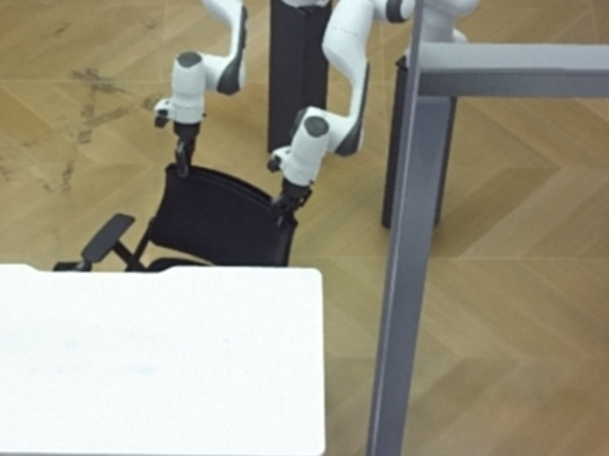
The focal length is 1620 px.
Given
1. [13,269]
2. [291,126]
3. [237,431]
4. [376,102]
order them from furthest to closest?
1. [376,102]
2. [291,126]
3. [13,269]
4. [237,431]

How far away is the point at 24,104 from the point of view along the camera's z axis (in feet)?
18.825

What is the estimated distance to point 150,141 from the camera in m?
5.641

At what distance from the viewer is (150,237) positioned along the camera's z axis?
181.14 inches

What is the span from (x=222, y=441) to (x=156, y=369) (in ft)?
0.901

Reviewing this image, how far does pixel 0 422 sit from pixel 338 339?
4.605ft

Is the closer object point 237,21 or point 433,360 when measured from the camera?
point 237,21

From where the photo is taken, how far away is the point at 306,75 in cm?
523.1

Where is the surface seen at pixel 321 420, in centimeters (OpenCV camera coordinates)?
(4.3, 48.3, 405.7)

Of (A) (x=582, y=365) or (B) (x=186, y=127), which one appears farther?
(A) (x=582, y=365)

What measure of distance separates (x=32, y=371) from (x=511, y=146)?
2201mm

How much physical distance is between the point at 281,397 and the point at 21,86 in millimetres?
2164

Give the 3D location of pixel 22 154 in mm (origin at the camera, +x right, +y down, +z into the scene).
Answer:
(-975, -253, 5582)

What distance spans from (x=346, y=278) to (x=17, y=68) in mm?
1509

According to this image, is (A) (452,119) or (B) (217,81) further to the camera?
(A) (452,119)

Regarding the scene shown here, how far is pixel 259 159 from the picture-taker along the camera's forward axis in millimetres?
5602

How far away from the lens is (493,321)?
518.5 centimetres

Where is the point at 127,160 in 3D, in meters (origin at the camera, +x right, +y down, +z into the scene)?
(-0.612, -0.233, 5.580)

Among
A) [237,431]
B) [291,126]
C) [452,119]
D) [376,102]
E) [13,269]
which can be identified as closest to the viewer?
[237,431]

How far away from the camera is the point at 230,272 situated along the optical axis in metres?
4.349

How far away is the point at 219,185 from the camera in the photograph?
4.451 metres

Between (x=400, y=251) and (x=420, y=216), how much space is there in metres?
0.110

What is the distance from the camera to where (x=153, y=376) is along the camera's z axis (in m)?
4.125
